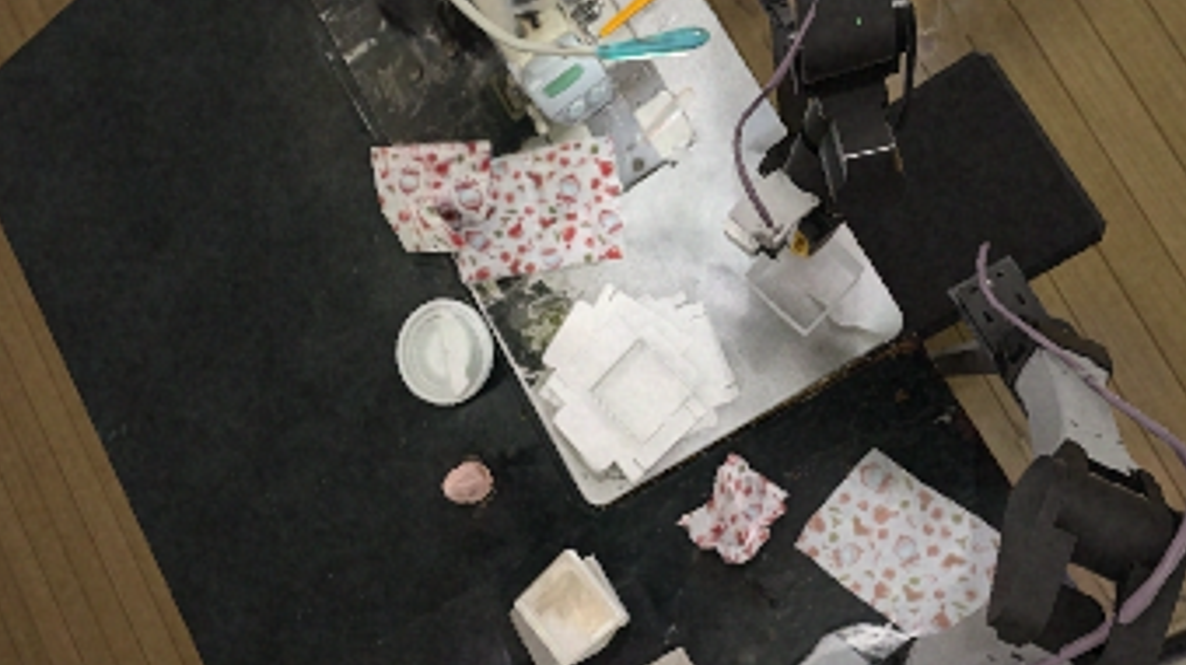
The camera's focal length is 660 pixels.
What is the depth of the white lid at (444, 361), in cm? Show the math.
True span ~ 15.2 cm
Edge pixels: (444, 301), (444, 406)
Span in the image = 406 - 301 = 105 px
Depth = focal length * true span / span in the image = 660 * 15.2 / 105 = 95.5 cm
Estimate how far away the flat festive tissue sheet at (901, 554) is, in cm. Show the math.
True span ~ 16.7 cm
Edge pixels: (866, 601), (945, 497)
Span in the image = sqrt((945 - 866)**2 + (601 - 497)**2) = 131 px
Depth = focal length * true span / span in the image = 660 * 16.7 / 131 = 84.1 cm
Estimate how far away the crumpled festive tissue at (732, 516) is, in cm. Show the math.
True span ~ 11.1 cm
Edge pixels: (712, 545), (762, 477)
Span in the image = sqrt((762 - 712)**2 + (545 - 477)**2) = 84 px
Depth = focal length * true span / span in the image = 660 * 11.1 / 84 = 87.2 cm
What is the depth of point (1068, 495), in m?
0.432
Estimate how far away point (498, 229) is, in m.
0.930
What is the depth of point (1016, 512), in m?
0.469
